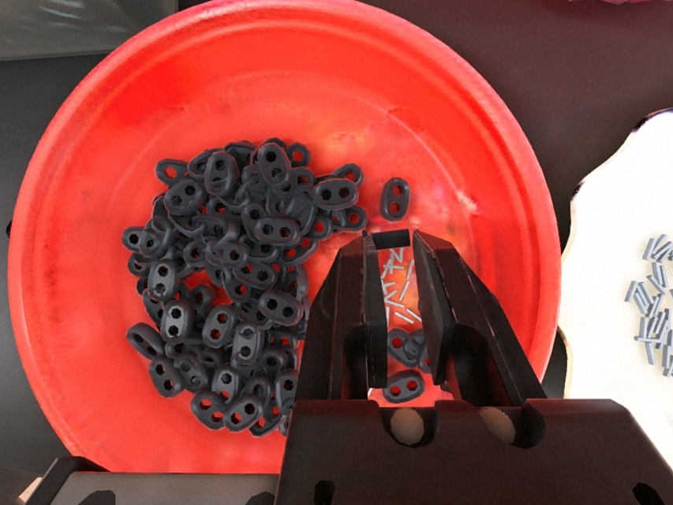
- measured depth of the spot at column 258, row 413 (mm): 130
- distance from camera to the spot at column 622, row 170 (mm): 107
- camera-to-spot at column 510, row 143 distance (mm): 106
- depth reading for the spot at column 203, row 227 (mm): 139
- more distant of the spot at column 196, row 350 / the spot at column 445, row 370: spot at column 196, row 350
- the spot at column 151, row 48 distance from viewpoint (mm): 129
